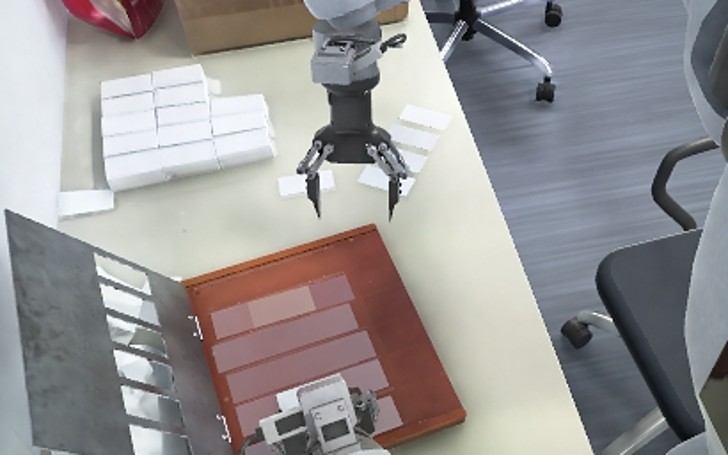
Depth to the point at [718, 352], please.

51.7 cm

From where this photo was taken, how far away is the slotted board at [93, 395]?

77.1 cm

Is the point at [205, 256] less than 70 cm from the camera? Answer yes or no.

no

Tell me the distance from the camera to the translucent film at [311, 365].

94.9 cm

